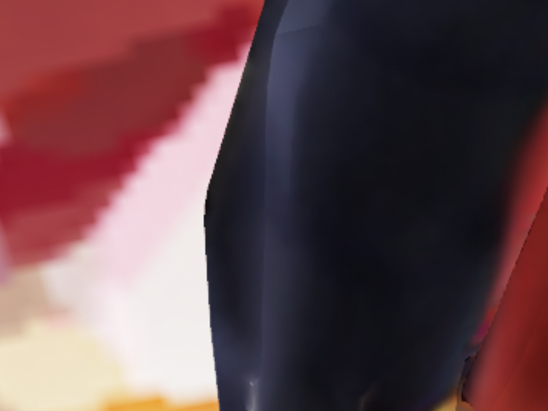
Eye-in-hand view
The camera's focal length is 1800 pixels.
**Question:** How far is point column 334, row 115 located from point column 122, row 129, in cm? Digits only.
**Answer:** 6.9

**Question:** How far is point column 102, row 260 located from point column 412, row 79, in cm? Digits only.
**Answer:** 8.0

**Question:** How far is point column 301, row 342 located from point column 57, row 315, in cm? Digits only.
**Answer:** 8.2

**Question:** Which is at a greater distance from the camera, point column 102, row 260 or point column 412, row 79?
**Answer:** point column 102, row 260

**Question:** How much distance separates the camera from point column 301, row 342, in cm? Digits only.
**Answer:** 12.9

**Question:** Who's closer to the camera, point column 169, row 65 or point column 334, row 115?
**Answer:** point column 334, row 115

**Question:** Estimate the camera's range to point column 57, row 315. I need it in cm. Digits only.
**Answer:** 20.6

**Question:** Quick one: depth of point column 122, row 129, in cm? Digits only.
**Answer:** 19.5

